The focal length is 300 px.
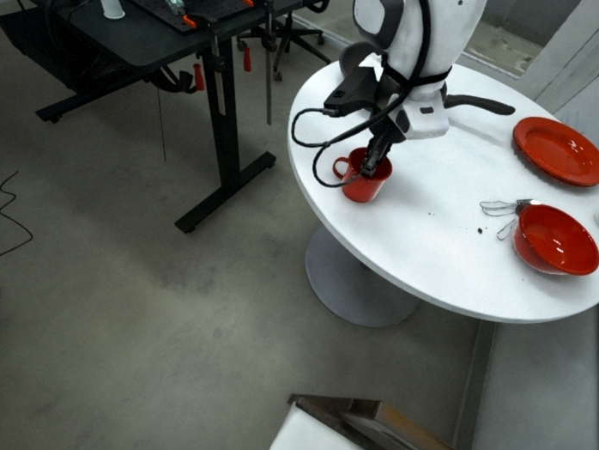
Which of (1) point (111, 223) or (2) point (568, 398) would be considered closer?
(2) point (568, 398)

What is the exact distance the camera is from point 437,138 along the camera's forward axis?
2.602ft

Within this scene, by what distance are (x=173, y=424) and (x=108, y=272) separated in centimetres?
62.9

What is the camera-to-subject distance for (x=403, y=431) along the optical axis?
517 mm

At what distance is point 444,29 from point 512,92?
88.0cm

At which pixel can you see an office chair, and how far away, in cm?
(287, 37), 212.4 cm

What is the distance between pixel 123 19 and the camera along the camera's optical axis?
0.741 metres

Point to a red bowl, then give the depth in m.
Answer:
(546, 234), 0.642 m

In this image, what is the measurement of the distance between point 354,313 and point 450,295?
73.6cm

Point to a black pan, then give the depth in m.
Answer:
[497, 107], 0.754 m

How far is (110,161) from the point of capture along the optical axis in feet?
4.981

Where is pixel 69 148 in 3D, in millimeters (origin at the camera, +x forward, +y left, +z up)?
(1523, 1131, 371)

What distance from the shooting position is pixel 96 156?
1521mm

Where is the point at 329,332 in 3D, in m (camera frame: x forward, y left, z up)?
(1.198, -0.123, -0.441)

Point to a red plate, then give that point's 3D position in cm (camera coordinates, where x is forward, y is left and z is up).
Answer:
(566, 161), at (79.8, -73.8, 17.5)

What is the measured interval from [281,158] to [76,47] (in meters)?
0.960

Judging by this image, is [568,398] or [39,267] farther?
[39,267]

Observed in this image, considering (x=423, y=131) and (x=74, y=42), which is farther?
(x=74, y=42)

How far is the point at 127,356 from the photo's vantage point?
41.79 inches

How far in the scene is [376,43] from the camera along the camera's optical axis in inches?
16.30

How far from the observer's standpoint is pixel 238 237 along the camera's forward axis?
1382mm
